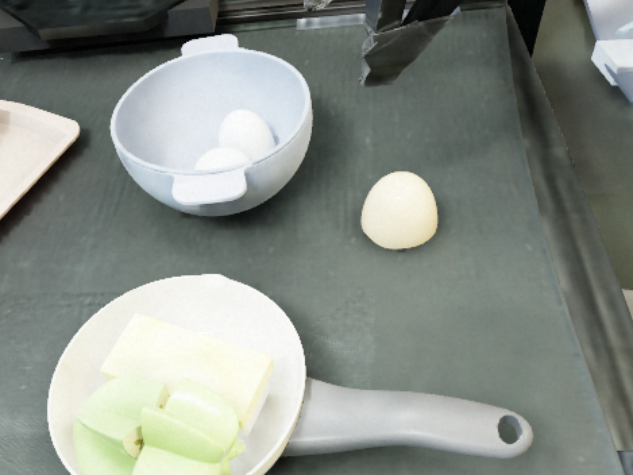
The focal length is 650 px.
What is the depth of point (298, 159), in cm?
37.1
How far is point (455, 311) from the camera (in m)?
0.331
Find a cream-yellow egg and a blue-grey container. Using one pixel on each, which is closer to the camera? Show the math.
Cream-yellow egg: at (388, 219), depth ≈ 35.0 cm
Blue-grey container: at (201, 97), depth ≈ 43.6 cm
Depths: 35.0 < 43.6
Closer to the camera: cream-yellow egg
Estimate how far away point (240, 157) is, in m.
0.386
